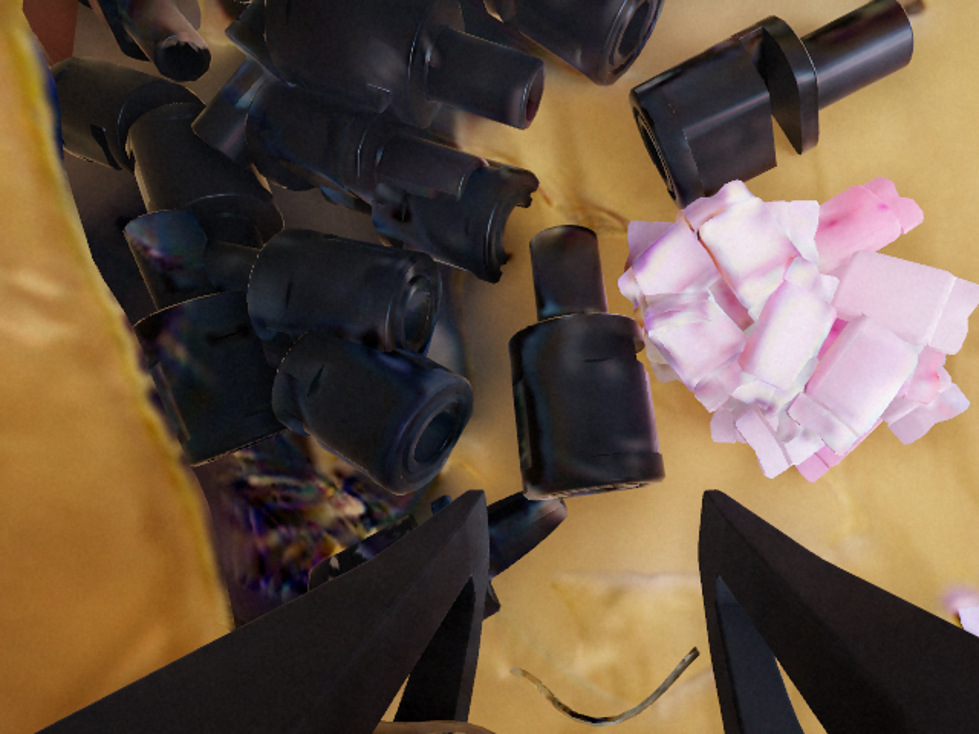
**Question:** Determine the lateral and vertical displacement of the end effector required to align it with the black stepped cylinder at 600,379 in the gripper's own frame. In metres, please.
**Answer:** 0.001 m right, then 0.019 m up

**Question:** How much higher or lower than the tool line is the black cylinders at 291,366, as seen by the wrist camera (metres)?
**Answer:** 0.017 m up

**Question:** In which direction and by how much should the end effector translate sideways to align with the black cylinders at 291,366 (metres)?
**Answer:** 0.060 m left

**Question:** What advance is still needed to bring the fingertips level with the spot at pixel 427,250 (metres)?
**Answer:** 0.056 m

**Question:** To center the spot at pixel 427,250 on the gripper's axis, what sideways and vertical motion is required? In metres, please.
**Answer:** 0.038 m left, then 0.033 m up

